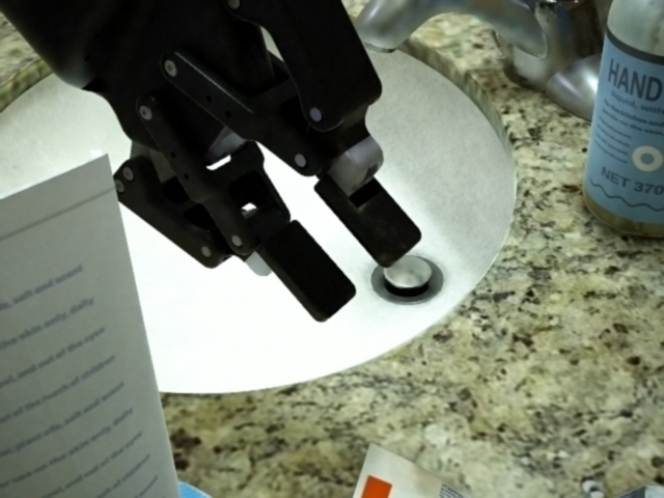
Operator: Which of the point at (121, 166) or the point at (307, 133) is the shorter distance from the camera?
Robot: the point at (307, 133)
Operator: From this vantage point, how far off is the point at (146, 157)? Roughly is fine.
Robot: 34 centimeters
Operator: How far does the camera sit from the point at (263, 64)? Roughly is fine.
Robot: 30 centimeters
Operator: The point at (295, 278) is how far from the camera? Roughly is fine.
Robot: 32 centimeters
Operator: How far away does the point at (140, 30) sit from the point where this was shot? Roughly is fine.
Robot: 30 centimeters
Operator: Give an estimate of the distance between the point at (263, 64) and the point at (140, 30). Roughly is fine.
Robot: 5 centimeters
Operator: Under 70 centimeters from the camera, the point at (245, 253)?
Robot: yes
